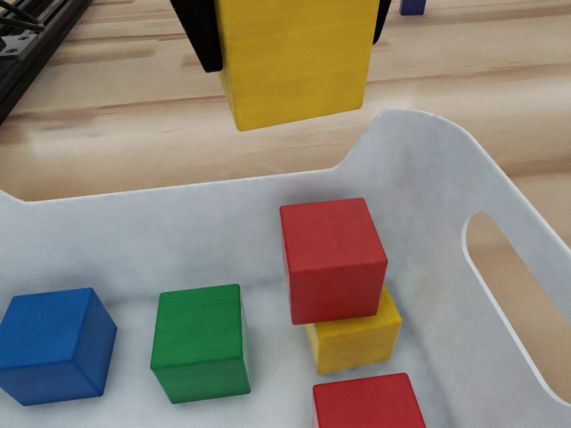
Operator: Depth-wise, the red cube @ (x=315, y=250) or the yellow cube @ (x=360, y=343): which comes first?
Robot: red cube
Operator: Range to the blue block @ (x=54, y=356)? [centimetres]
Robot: 13.3
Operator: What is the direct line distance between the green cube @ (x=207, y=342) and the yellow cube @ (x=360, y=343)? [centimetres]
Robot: 5.4
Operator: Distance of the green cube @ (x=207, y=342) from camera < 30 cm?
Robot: Yes
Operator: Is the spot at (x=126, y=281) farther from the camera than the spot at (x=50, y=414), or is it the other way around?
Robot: spot at (x=126, y=281)
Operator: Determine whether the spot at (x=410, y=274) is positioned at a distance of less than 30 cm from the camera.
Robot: Yes
